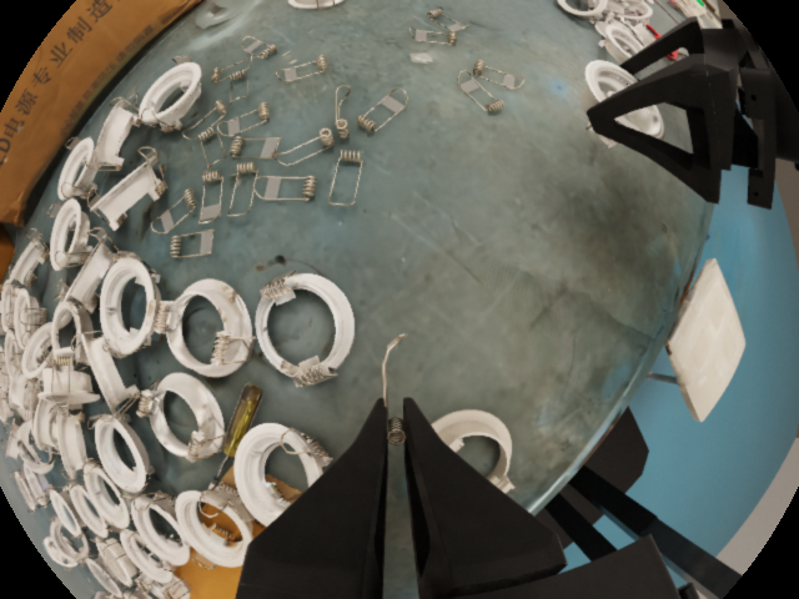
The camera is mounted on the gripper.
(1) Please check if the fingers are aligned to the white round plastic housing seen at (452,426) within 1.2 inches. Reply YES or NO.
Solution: NO
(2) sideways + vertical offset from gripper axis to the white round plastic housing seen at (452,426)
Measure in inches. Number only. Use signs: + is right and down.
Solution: 1.3, 2.0
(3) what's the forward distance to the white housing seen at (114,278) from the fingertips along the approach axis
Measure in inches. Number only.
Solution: 2.3
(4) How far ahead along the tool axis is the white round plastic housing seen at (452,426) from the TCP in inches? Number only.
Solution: 1.4
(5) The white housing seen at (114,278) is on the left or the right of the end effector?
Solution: left
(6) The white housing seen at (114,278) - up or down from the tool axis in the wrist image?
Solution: up
